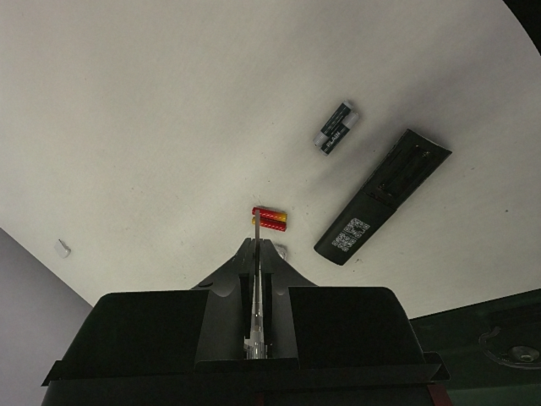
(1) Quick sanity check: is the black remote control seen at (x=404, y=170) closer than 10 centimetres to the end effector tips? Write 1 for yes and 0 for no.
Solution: 0
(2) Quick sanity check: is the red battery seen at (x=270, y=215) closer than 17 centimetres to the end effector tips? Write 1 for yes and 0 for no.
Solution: 1
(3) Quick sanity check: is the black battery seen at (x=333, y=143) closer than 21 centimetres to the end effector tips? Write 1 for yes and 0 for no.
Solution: 1
